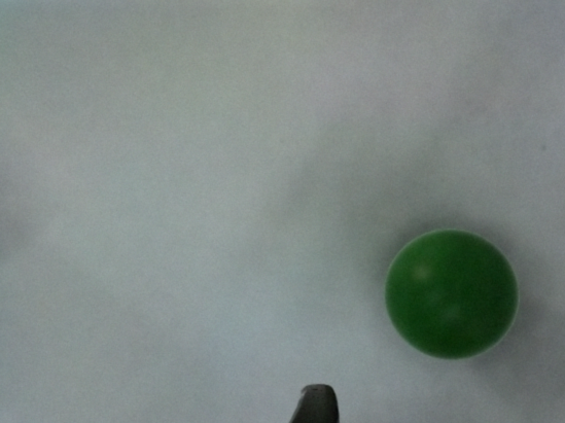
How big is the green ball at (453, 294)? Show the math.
Real span ~ 4.2 cm
Opposite edges: (384, 294), (519, 294)
Span in pixels = 519 - 384 = 135 px
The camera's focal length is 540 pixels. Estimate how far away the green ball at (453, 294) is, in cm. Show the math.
Depth = focal length * real span / span in pixels = 540 * 4.2 / 135 = 16.8 cm
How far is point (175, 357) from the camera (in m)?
0.205
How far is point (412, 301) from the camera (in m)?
0.166
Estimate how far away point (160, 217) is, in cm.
20.2
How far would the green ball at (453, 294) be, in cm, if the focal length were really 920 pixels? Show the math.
Depth = focal length * real span / span in pixels = 920 * 4.2 / 135 = 28.6 cm
